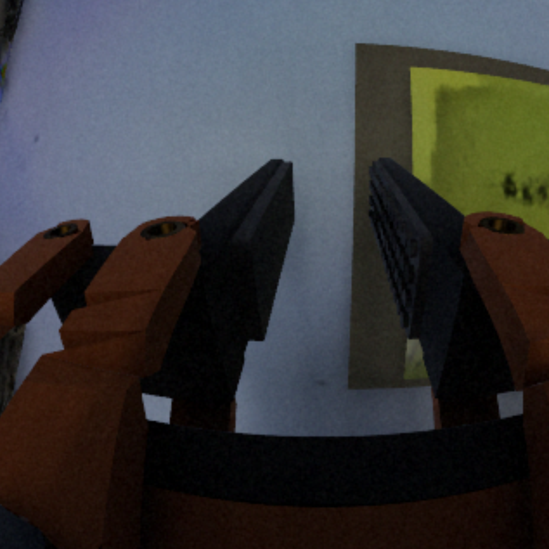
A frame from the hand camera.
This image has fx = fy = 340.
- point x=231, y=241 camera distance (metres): 0.052
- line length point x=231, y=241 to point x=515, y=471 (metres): 0.046
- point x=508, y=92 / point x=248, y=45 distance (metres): 0.147
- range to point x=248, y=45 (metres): 0.156
